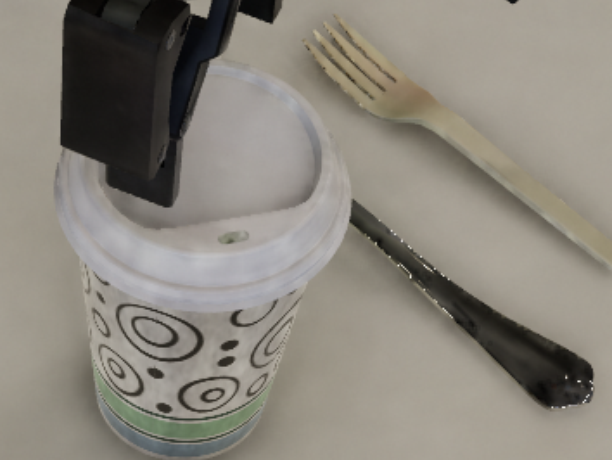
Does the surface at column 318, row 76 appear deeper in the image than the surface at column 175, row 277?
(1) Yes
(2) No
1
dist the beige utensil seen at column 393, row 108 to the surface at column 453, row 452?
(1) 24.3 cm
(2) 15.1 cm
2
distance camera the surface at column 196, row 433
(1) 51.0 cm
(2) 79.8 cm
2
Looking at this photo, is the beige utensil seen at column 393, row 108 or the surface at column 235, row 87 farther from where the picture was taken?
(1) the surface at column 235, row 87
(2) the beige utensil seen at column 393, row 108
2
